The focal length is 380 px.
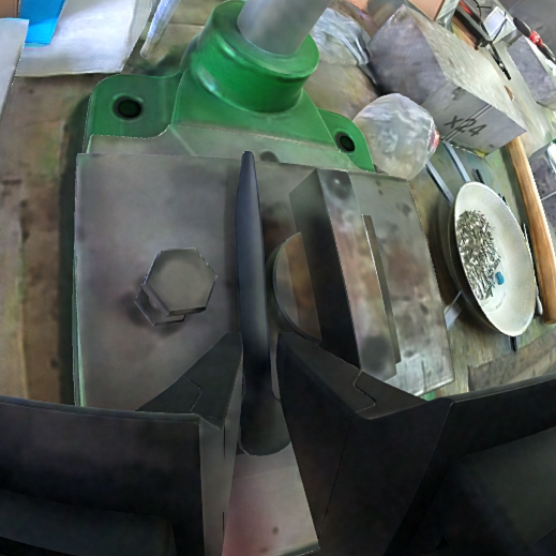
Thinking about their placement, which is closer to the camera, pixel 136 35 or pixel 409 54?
pixel 136 35

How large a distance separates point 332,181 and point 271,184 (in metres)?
0.028

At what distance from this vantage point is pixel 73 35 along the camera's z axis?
157mm

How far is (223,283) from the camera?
117 millimetres

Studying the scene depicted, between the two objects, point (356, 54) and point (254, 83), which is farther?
point (356, 54)

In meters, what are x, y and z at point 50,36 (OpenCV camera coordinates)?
(-0.123, -0.134, 0.152)

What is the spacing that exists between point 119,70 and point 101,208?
0.355 feet

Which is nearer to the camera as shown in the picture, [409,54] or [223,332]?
[223,332]

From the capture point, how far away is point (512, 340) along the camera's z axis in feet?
0.893

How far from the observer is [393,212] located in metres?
0.165

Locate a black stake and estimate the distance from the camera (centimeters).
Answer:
(257, 397), 10.6 centimeters

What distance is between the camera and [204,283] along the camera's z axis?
89mm

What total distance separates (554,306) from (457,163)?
0.168m

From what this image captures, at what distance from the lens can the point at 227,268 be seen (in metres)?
0.119

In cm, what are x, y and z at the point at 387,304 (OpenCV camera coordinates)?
(4.0, 1.0, 13.3)

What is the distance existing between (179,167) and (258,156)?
4.3 centimetres

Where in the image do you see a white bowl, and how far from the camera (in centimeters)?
[507, 315], 26.5 centimeters

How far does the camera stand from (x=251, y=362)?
0.355 feet

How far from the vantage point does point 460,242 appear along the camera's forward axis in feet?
0.847
